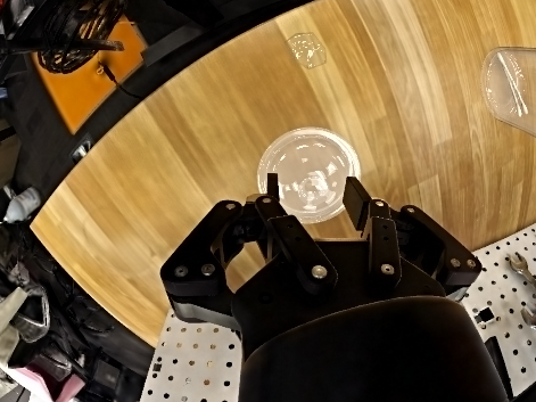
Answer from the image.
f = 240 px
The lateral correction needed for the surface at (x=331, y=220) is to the right.
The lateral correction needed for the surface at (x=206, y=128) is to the left.
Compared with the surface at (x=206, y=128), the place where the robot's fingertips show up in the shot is lower.
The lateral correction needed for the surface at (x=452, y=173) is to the right.
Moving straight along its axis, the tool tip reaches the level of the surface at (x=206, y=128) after 0.049 m.
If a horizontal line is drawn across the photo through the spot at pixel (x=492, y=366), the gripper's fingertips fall above it.
